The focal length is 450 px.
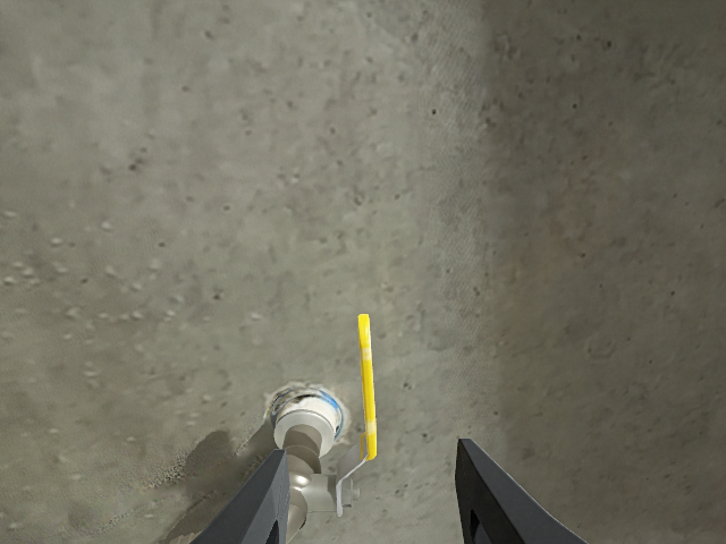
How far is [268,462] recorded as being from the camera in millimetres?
98

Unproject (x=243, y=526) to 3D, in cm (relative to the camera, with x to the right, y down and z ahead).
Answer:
(-2.0, 4.2, 7.5)

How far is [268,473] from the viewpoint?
94 mm

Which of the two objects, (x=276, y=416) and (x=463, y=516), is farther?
(x=276, y=416)

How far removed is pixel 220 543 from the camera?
7.1 cm

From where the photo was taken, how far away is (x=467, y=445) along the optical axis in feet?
0.326

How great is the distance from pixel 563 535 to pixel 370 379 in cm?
9.7

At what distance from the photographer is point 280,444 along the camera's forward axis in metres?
0.225

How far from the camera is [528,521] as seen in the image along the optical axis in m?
0.071

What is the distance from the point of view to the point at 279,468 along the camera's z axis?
0.099 m

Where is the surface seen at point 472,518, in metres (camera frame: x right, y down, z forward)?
(0.023, 0.051, 0.095)

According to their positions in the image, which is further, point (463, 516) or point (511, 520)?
point (463, 516)

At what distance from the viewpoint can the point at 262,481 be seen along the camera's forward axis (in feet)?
0.297

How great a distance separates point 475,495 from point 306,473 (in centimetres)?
11.9

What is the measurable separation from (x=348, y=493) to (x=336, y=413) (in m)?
0.052

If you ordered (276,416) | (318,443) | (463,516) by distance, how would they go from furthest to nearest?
(276,416) → (318,443) → (463,516)

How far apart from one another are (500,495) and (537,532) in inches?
0.42
